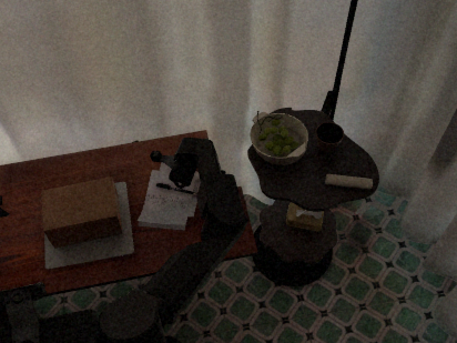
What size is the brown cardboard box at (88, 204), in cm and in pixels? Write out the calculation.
Physical span ≈ 22.0 cm
Endpoints: (42, 214), (118, 199)
Span in the image = √((118 − 42)² + (214 − 199)²) = 77 px
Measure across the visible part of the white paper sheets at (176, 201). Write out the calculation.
Physical span ≈ 17.0 cm
Endpoints: (146, 193), (196, 207)
Span in the image = √((196 − 146)² + (207 − 193)²) = 52 px
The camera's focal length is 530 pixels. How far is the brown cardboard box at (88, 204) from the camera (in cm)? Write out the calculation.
Distance = focal length × physical span ÷ span in the image = 530 × 22.0 ÷ 77 = 151.4 cm
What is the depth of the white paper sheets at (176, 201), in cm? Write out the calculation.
Distance = focal length × physical span ÷ span in the image = 530 × 17.0 ÷ 52 = 173.3 cm
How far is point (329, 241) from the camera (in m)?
1.936
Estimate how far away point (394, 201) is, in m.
2.243
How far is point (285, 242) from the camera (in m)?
1.938
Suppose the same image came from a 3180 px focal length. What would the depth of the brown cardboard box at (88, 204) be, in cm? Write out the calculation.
Distance = focal length × physical span ÷ span in the image = 3180 × 22.0 ÷ 77 = 908.6 cm
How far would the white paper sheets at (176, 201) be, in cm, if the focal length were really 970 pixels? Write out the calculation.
Distance = focal length × physical span ÷ span in the image = 970 × 17.0 ÷ 52 = 317.1 cm
